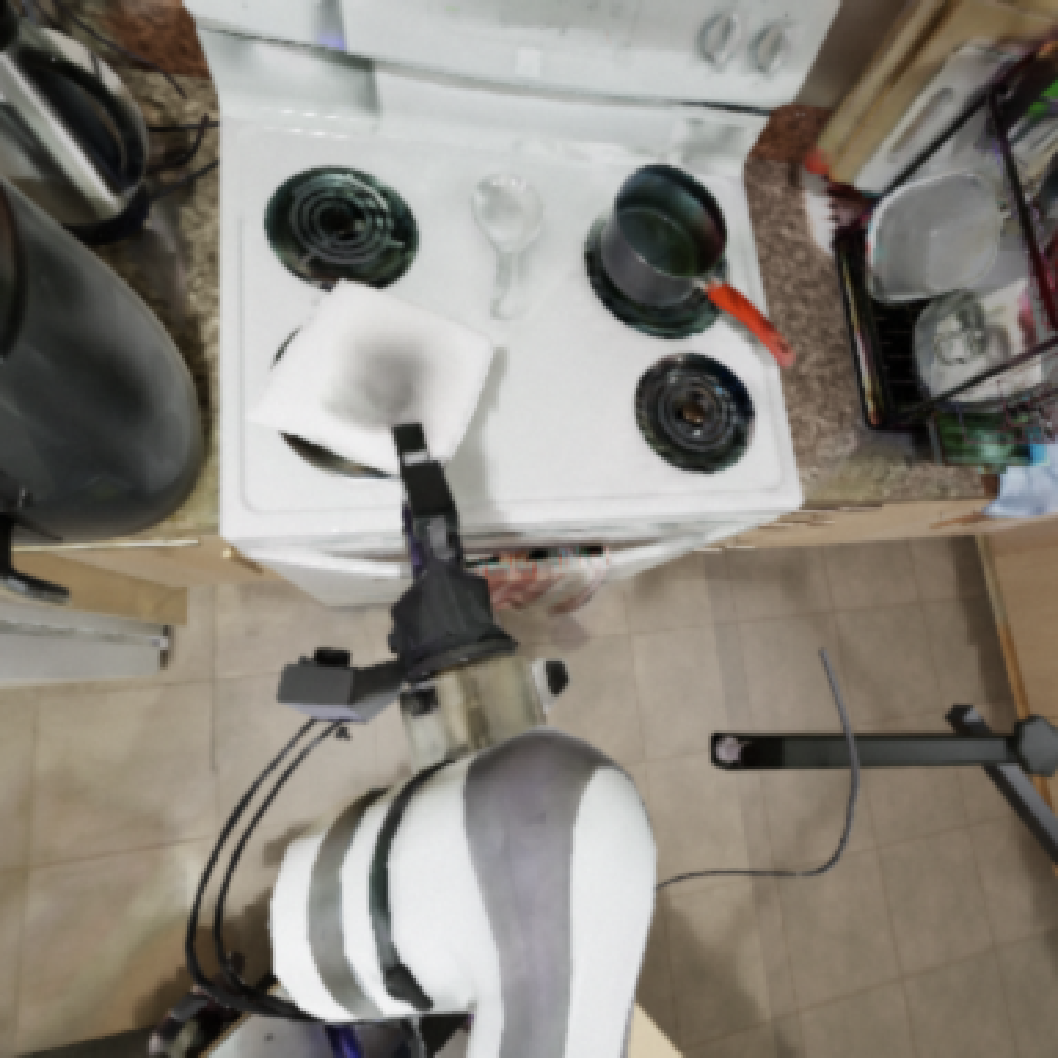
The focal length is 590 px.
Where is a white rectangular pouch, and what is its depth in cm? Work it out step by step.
Location: (403, 365)
Edges: (289, 344), (470, 416)
Span in pixels = sqrt((470 - 289)^2 + (416 - 344)^2) = 195 px
Actual span ≈ 14.4 cm
Depth = focal length * actual span / span in pixels = 590 * 14.4 / 195 = 43.6 cm
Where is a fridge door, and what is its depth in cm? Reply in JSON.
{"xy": [53, 657], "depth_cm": 92.6}
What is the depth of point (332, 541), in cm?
73.5
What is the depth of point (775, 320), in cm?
98.6
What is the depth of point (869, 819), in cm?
177.4
